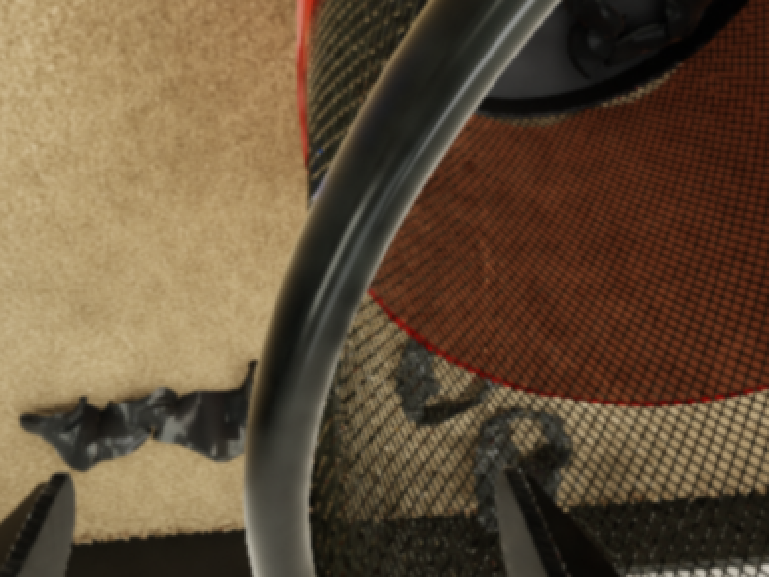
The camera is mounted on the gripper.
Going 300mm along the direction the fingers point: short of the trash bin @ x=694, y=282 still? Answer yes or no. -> No.
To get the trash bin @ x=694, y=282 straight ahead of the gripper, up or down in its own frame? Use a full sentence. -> To aim directly at the trash bin @ x=694, y=282, the end effector must shift, in its own frame, down.
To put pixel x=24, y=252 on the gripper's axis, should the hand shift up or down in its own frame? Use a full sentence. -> In the gripper's own frame, the vertical direction toward pixel x=24, y=252 is down.
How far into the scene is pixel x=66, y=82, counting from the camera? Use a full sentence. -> The distance between the lens and pixel x=66, y=82 is 362mm.
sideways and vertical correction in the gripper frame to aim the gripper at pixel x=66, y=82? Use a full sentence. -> In gripper coordinates, pointing the fingers straight at pixel x=66, y=82 calls for a shift of 93mm left and 26mm down.
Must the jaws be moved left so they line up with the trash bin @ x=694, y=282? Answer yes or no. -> No.
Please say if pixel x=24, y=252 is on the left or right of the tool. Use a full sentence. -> Relative to the end effector, pixel x=24, y=252 falls on the left.
